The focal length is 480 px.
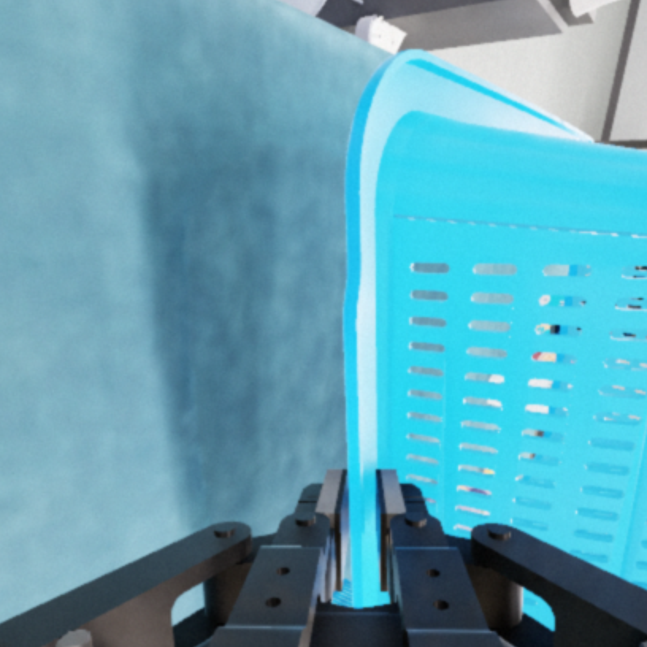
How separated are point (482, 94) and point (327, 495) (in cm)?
15.5

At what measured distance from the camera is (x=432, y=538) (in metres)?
0.099

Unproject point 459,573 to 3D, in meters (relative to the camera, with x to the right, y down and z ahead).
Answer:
(0.024, 0.043, 0.076)

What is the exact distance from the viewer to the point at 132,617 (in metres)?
0.080

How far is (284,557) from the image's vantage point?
0.275 feet

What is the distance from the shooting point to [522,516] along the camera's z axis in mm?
134

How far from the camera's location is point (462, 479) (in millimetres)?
140

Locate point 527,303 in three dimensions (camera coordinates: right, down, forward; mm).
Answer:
(53, -4, 122)

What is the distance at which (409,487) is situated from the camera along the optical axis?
0.141 metres

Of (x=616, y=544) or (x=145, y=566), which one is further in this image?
(x=616, y=544)

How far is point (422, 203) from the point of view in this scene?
0.130m

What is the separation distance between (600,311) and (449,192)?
4.8 centimetres

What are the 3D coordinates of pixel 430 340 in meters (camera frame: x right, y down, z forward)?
(0.031, 0.005, 0.136)

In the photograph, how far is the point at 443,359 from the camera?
135 millimetres

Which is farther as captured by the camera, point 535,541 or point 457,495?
point 457,495

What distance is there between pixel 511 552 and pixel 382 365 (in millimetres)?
67

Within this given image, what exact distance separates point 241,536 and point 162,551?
0.017 meters

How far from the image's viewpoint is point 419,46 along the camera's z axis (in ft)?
2.191

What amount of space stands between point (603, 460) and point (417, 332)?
0.200 ft
